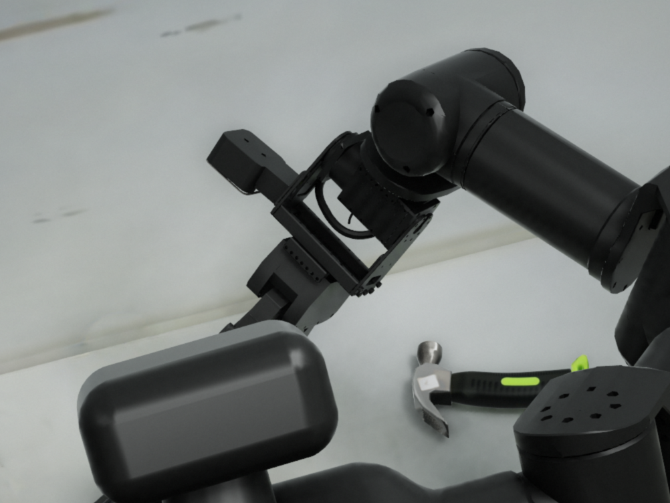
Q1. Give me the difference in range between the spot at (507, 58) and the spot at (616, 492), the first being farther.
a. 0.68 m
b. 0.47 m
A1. b

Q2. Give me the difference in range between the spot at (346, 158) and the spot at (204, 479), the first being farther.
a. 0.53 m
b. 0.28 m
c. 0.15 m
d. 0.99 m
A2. a

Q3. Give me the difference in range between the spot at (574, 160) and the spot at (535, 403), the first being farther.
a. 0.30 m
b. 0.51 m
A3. a

